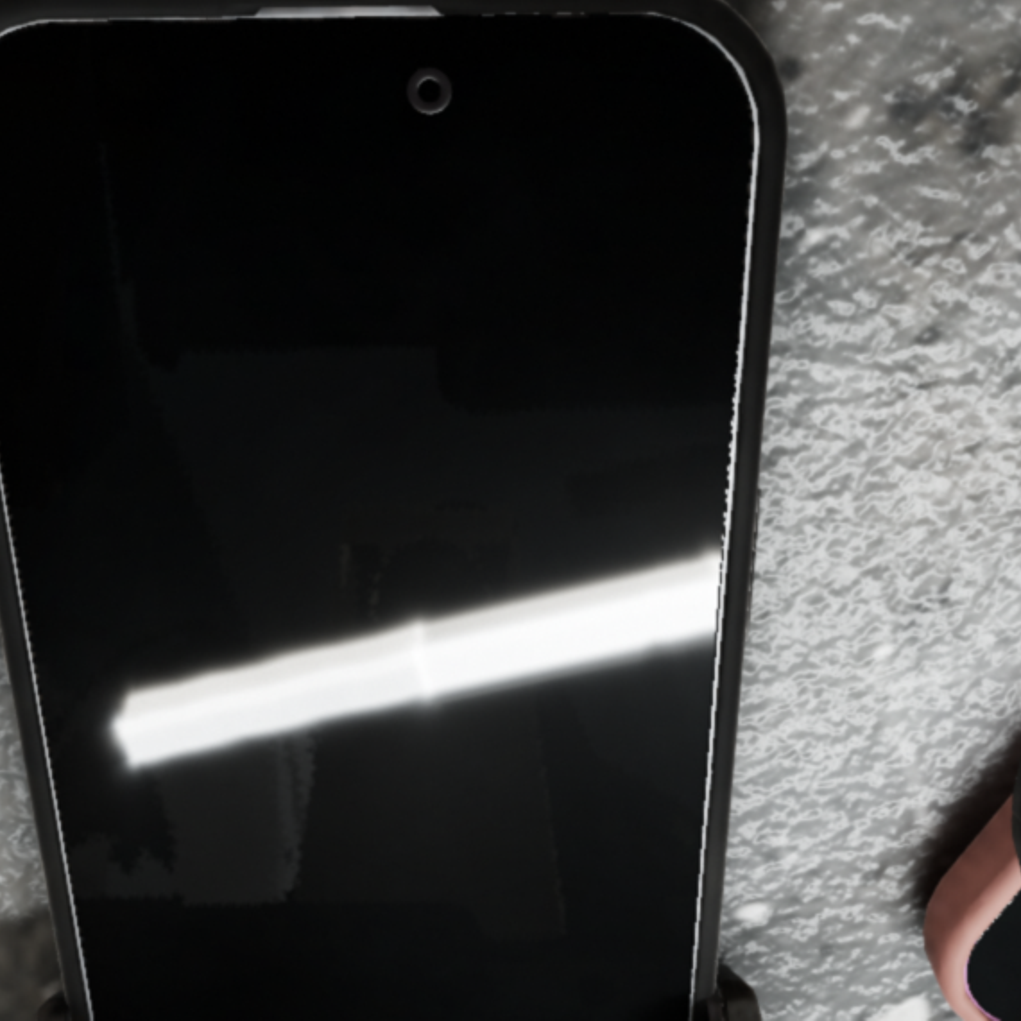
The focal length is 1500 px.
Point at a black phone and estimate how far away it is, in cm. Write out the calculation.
Position in the image: (226, 452)
Edge pixels: (5, 513), (730, 513)
Size in pixels = 730 - 5 = 725 px
Actual size: about 7.0 cm
Distance from the camera = focal length * actual size / size in pixels = 1500 * 7.0 / 725 = 14.5 cm
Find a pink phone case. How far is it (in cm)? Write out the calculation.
Position in the image: (957, 926)
Edge pixels: (950, 1006), (993, 817)
Size in pixels = sqrt((993 - 950)^2 + (1006 - 817)^2) = 194 px
Actual size: about 2.3 cm
Distance from the camera = focal length * actual size / size in pixels = 1500 * 2.3 / 194 = 17.8 cm
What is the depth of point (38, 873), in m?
0.176
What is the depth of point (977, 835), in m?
0.179
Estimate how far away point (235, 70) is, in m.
0.126
